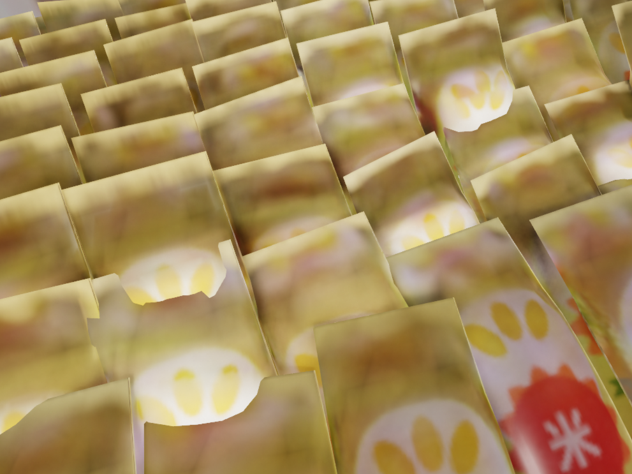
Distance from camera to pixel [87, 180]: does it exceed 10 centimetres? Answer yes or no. Yes.
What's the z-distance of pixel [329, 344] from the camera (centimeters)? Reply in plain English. Pixel [329, 344] has a depth from the camera of 10.8 centimetres.
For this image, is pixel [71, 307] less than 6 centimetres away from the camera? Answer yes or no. No.
